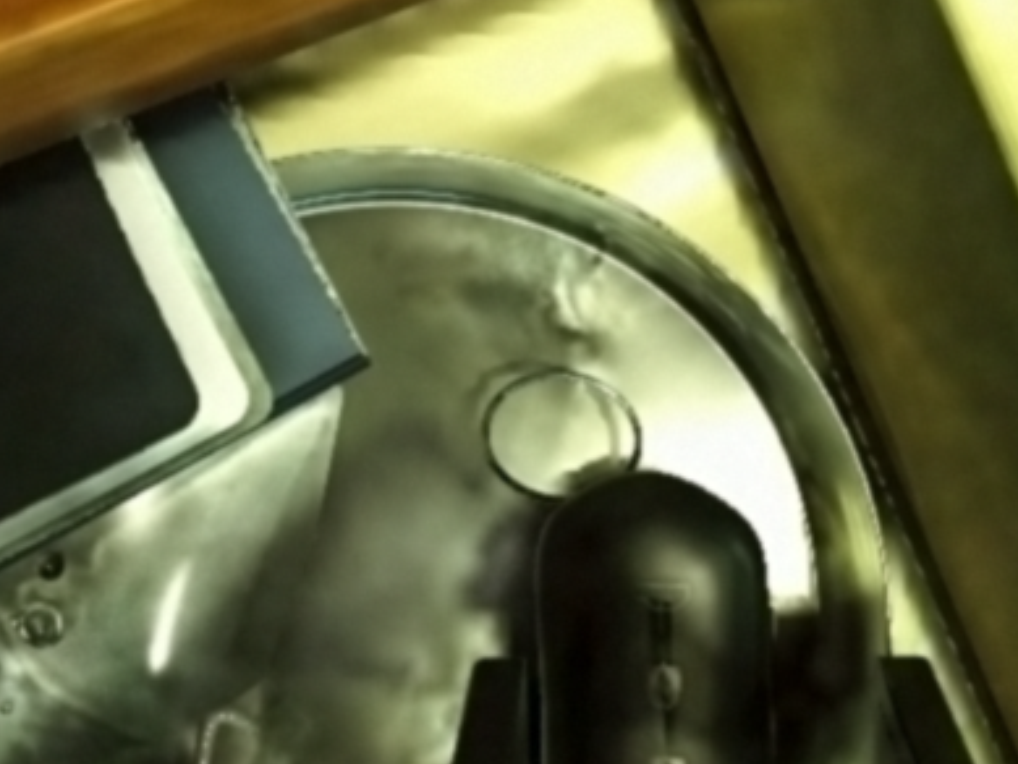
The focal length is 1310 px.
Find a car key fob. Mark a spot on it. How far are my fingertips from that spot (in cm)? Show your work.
Where the fingertips would meet: pixel (696, 711), depth ≈ 17.1 cm
Car key fob: pixel (621, 637), depth ≈ 17.1 cm
Forward = object depth - fingertip depth = 17.1 - 17.1 = 0.0 cm
Right of the fingertips ≈ -1.0 cm
Down from the fingertips ≈ -1.0 cm
Total distance = √(forward² + right² + down²) = √(0.0² + (-1.0)² + (-1.0)²) = 1.4 cm
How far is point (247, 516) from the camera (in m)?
0.174
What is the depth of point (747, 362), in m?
0.194
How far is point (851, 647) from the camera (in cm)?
18.7
